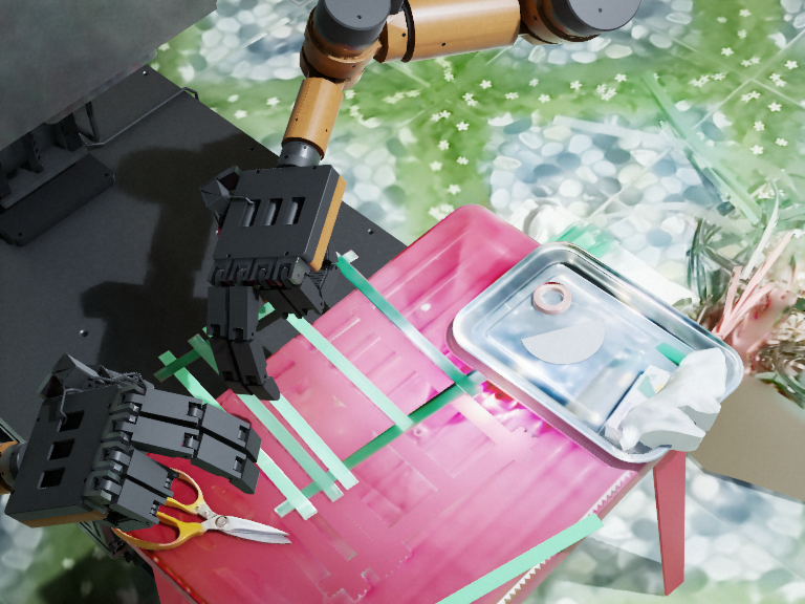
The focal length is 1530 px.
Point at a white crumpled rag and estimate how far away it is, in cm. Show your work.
Position in the image: (706, 373)
Edge pixels: (645, 445), (726, 369)
Apparent size = sqrt((726 - 645)**2 + (445 - 369)**2) = 111 px
True size ~ 12.9 cm
Distance from the camera = focal length * true size / apparent size = 1530 * 12.9 / 111 = 177.8 cm
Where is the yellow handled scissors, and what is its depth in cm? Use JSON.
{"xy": [254, 529], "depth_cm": 165.3}
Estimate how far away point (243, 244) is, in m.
1.675
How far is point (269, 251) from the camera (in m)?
1.651
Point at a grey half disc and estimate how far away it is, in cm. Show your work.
Position in the image: (577, 349)
Edge pixels: (532, 355), (604, 336)
Apparent size = sqrt((604 - 532)**2 + (355 - 336)**2) = 74 px
True size ~ 8.8 cm
Distance from the camera = focal length * true size / apparent size = 1530 * 8.8 / 74 = 181.9 cm
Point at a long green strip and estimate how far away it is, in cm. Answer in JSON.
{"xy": [519, 562], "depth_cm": 161.2}
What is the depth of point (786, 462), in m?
2.203
